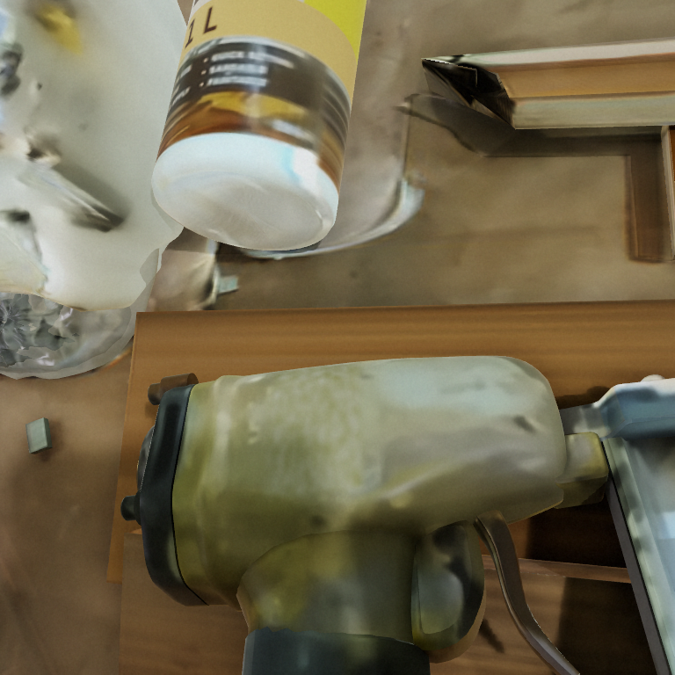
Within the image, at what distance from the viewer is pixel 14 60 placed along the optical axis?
20.9cm

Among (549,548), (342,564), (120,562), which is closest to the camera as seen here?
(342,564)

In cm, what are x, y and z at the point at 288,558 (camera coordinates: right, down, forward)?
(-1.3, 5.7, 16.7)

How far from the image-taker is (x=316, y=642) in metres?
0.153

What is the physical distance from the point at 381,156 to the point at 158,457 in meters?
0.181

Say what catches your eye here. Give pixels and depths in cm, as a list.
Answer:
- glue bottle (221,142): 23.5 cm
- long wooden strip (571,97): 24.0 cm
- small grey-green block (37,441): 30.9 cm
- olive green nail gun (331,523): 16.7 cm

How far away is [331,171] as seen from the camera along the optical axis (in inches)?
10.10

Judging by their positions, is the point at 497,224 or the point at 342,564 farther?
the point at 497,224

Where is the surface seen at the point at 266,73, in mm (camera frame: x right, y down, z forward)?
(-27, -99, 244)

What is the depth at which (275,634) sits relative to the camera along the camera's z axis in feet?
0.521

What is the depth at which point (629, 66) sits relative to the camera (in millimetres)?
241

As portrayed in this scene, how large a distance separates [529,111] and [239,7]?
11.9 cm

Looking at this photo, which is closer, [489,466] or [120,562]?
[489,466]

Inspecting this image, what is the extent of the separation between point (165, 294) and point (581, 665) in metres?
0.233

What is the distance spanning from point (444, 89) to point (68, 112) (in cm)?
15.1

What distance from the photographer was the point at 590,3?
0.291m

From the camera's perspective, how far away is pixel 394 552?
0.166m

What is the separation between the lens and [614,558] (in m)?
0.199
